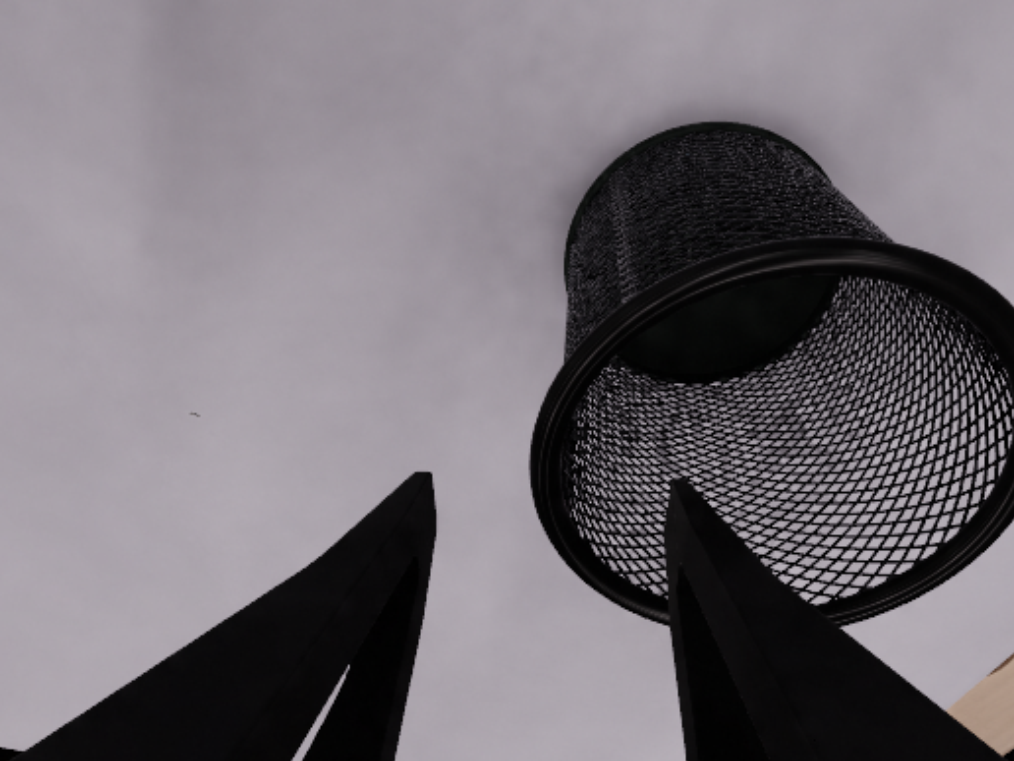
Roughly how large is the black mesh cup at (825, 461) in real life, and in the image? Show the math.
True size ~ 10.3 cm
Endpoints: (564, 272), (968, 564)
Apparent size = sqrt((968 - 564)**2 + (564 - 272)**2) = 498 px
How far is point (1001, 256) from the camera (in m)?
0.196
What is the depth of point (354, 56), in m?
0.172
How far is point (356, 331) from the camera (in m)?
0.217
